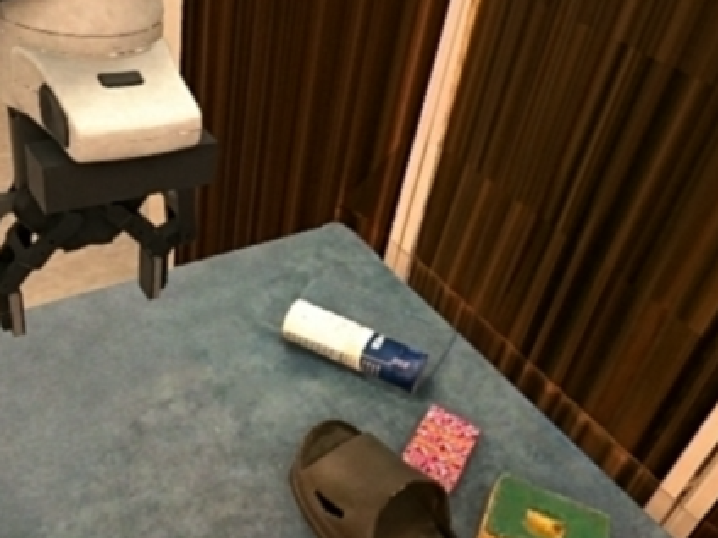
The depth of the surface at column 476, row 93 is 101 cm.
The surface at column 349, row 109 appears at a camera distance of 117 cm.
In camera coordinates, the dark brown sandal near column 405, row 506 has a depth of 73 cm.
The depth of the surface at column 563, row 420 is 102 cm.
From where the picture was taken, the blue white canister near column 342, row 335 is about 87 cm away.
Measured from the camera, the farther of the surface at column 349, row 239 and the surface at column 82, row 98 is the surface at column 349, row 239.
